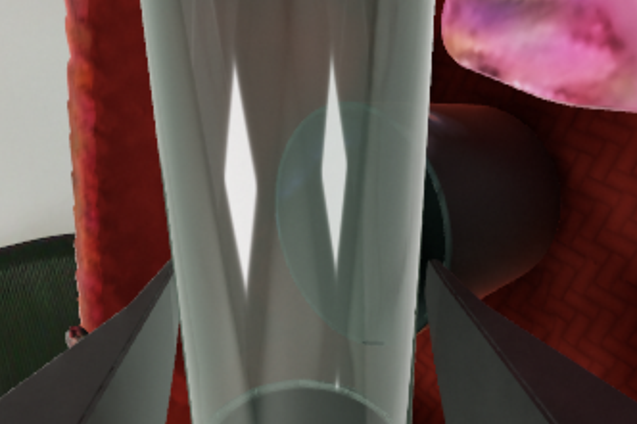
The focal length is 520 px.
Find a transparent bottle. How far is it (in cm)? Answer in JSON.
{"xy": [309, 246], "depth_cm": 11.9}
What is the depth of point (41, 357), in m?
0.833
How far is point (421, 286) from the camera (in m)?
0.246
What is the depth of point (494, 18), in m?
0.117
